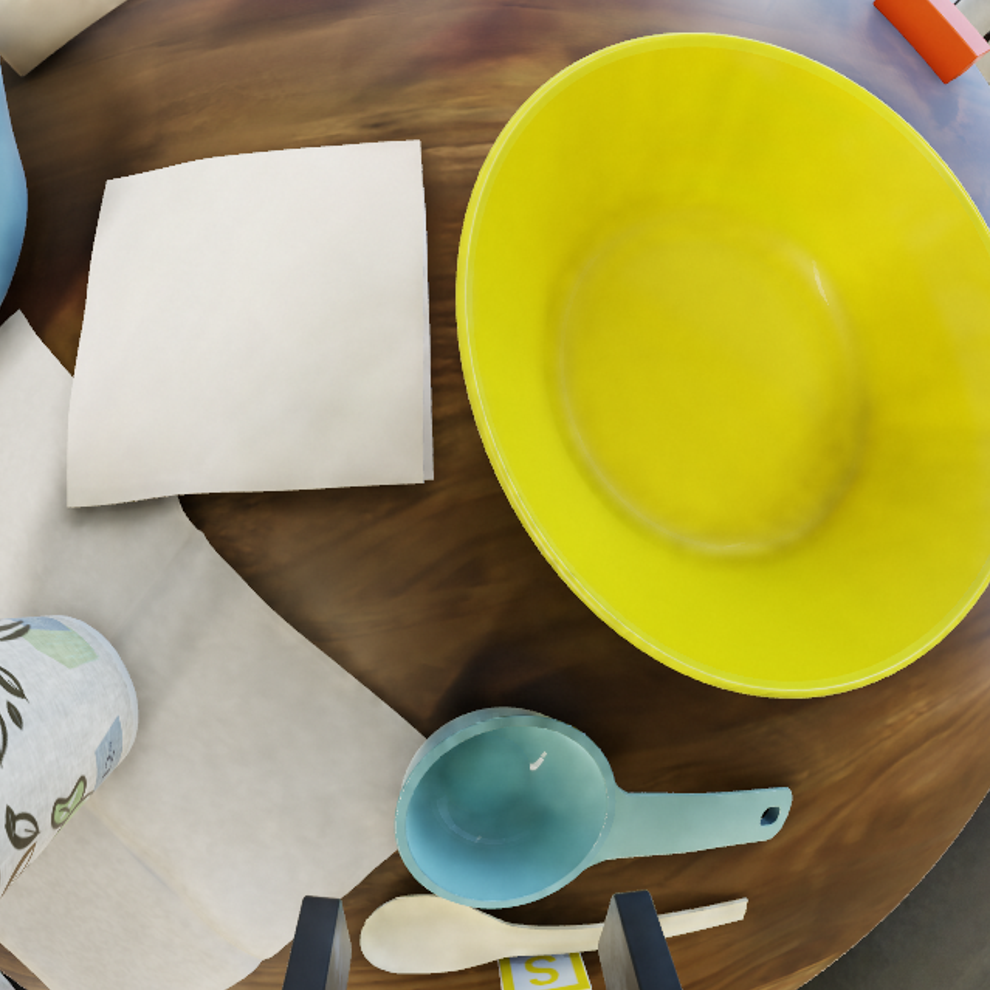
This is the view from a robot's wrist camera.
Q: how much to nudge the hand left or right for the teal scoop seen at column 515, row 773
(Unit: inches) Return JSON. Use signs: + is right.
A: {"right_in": 0.6}
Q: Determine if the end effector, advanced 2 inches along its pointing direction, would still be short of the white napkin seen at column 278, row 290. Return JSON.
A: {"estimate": true}
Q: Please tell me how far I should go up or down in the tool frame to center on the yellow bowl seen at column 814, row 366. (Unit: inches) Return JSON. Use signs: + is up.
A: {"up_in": 4.1}
